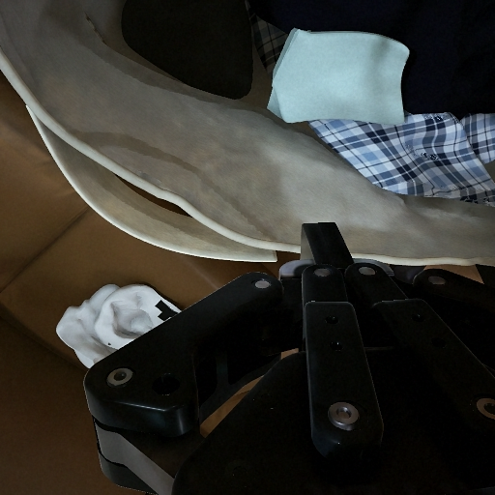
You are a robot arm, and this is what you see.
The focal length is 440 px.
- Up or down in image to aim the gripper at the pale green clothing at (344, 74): up
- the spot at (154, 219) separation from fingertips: 12.2 centimeters
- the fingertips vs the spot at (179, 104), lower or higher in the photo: lower
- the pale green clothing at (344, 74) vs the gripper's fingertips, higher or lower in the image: higher
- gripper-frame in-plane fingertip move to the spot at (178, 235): left by 6.7 centimeters and down by 3.3 centimeters
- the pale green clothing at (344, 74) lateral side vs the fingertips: right
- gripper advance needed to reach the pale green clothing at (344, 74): 21.9 centimeters
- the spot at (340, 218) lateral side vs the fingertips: right
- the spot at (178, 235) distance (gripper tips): 11.3 centimeters
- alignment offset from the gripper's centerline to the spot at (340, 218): right by 4.5 centimeters and down by 4.7 centimeters
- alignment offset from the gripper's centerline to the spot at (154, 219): left by 8.1 centimeters and down by 2.4 centimeters
